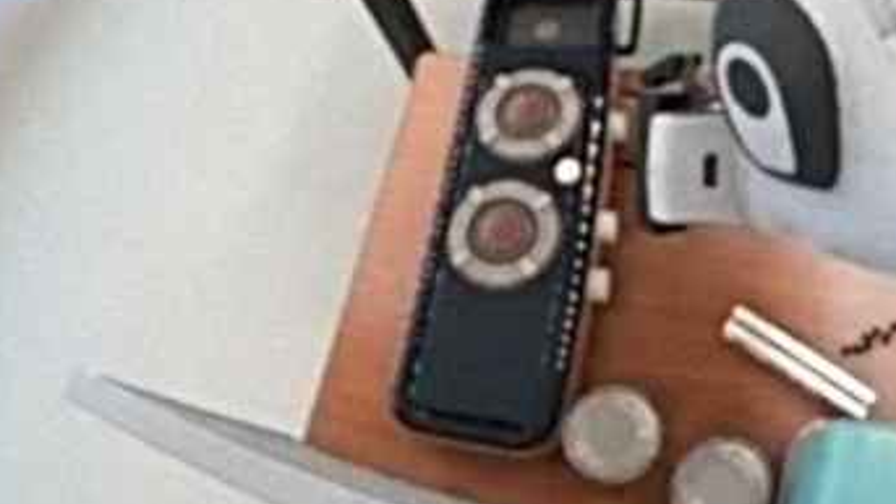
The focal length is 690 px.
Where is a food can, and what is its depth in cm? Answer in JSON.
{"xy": [704, 489], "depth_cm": 37.7}
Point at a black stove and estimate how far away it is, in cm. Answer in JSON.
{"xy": [510, 186], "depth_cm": 55.0}
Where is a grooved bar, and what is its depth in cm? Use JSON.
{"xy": [842, 393], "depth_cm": 41.8}
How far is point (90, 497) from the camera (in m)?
1.432
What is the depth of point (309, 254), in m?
1.540
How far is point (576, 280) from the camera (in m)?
0.500
